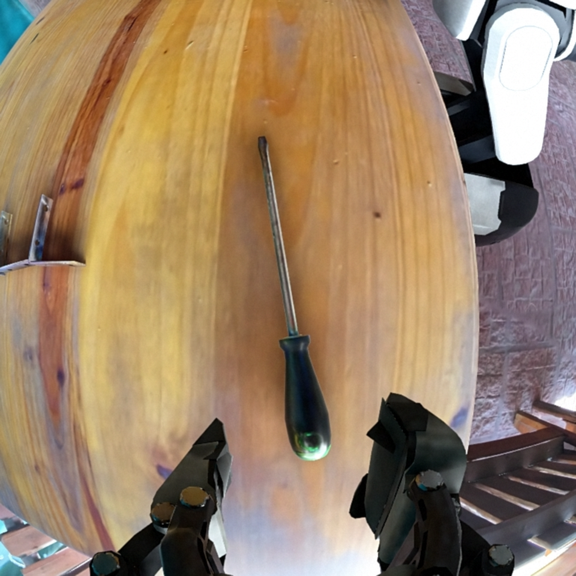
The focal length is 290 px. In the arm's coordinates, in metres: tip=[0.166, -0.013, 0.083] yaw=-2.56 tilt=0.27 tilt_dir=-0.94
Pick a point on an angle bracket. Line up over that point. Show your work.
Angle bracket: pixel (43, 216)
Where the gripper would land: (296, 411)
Offset right in the picture ~ -0.218 m
Offset up in the picture ~ 0.135 m
Picture right, in the arm's axes = (cos(yaw), sin(yaw)) = (cos(-2.56), sin(-2.56)) = (-0.836, -0.549)
Picture up, in the arm's axes = (-sin(yaw), cos(yaw)) = (0.549, -0.836)
Move = offset right * picture right + offset up * picture up = -0.218 * (-0.836, -0.549) + 0.135 * (0.549, -0.836) = (0.256, 0.007) m
New position = tip + move = (0.166, -0.013) + (0.256, 0.007) = (0.422, -0.006) m
Length of the move = sqrt(0.256**2 + 0.007**2) = 0.256 m
Lined up already (within 0.02 m)? 0.256 >= 0.02, so no
